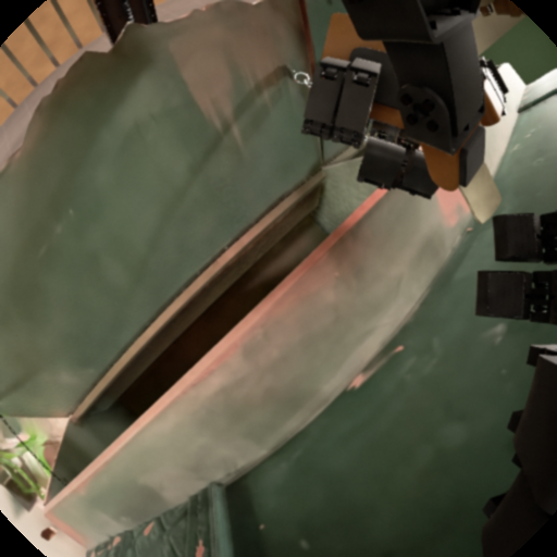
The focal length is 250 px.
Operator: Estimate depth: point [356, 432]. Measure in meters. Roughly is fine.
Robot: 0.18 meters.
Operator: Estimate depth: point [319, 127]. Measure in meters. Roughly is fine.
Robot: 0.19 meters.
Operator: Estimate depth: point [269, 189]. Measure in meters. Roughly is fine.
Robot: 0.50 meters.
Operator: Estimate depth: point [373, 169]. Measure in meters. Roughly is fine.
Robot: 0.14 meters.
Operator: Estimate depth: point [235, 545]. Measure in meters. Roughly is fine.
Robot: 0.12 meters.
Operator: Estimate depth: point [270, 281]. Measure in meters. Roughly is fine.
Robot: 0.81 meters.
